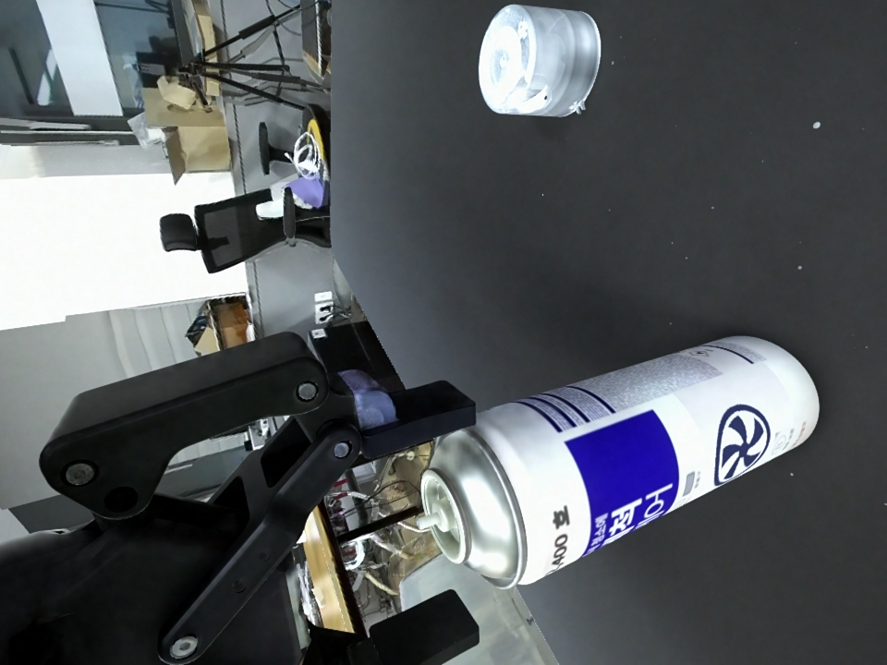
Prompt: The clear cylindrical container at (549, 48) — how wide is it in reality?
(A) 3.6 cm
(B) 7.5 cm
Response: B

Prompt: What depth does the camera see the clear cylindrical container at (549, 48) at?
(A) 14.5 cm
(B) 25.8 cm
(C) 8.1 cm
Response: B

